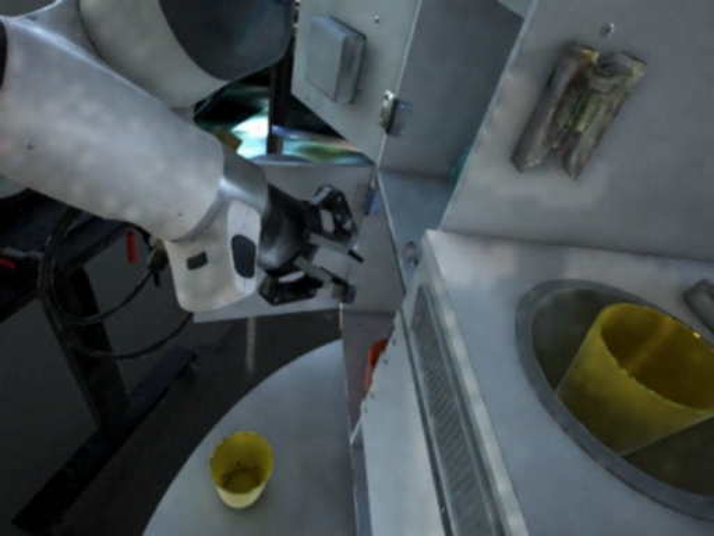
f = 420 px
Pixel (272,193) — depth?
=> 35.0 cm.
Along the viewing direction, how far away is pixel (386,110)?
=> 53.5 cm.
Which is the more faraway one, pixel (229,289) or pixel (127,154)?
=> Pixel (229,289).
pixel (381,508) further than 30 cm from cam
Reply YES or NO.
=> YES.
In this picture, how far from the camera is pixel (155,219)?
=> 28.4 cm.
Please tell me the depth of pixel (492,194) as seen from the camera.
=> 31.2 cm.
